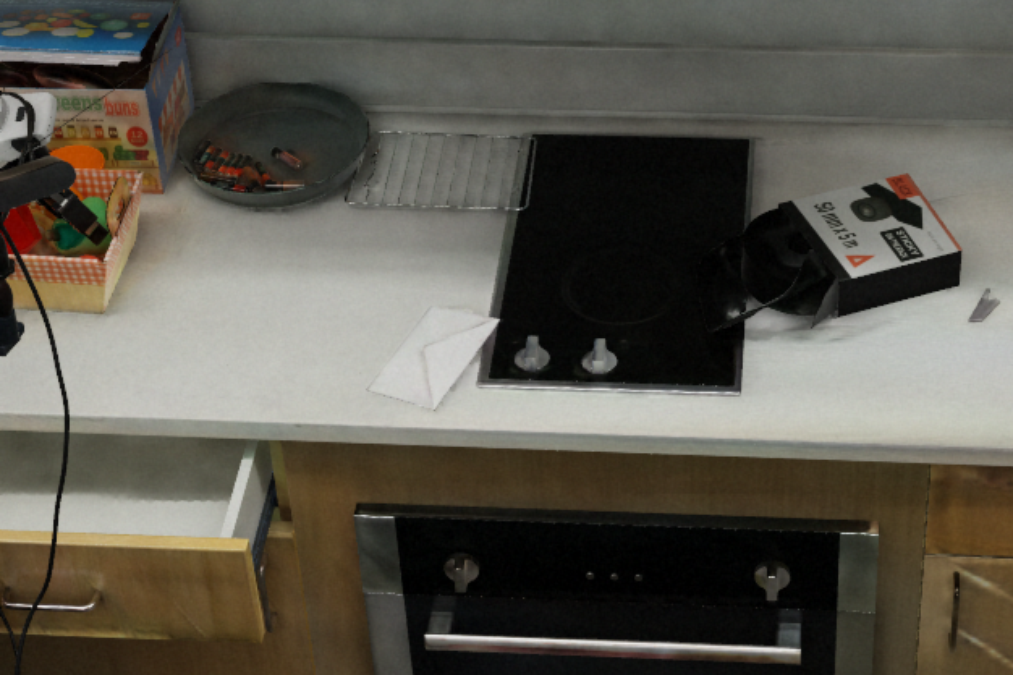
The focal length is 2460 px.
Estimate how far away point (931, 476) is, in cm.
276.0
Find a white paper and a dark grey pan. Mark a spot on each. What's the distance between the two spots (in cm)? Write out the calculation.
White paper: at (447, 335), depth ≈ 286.5 cm
Dark grey pan: at (267, 115), depth ≈ 323.0 cm
Gap in the image plane ≈ 37.8 cm
Depth gap = 323.0 - 286.5 = 36.5 cm
Straight-line distance = sqrt(gap in the image plane^2 + depth gap^2) = sqrt(37.8^2 + 36.5^2) = 52.5 cm
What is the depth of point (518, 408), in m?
2.77
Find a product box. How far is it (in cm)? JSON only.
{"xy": [855, 240], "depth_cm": 290.2}
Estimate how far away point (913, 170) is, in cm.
310.1
